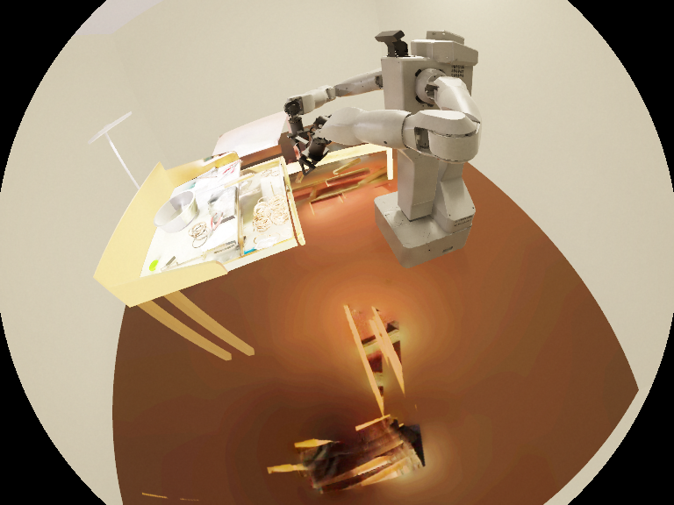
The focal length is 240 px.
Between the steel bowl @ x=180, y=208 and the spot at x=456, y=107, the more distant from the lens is the steel bowl @ x=180, y=208.
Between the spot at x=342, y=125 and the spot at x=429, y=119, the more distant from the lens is the spot at x=342, y=125.
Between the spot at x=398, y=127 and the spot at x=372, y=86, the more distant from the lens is the spot at x=372, y=86.
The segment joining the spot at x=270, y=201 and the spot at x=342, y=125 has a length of 486 mm.
